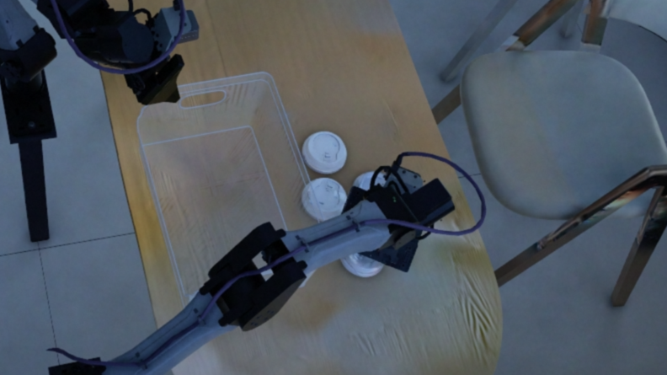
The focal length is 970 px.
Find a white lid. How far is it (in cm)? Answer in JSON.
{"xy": [322, 147], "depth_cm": 174.4}
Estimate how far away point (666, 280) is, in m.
2.434
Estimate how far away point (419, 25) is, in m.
2.713
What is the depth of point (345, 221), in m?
1.336
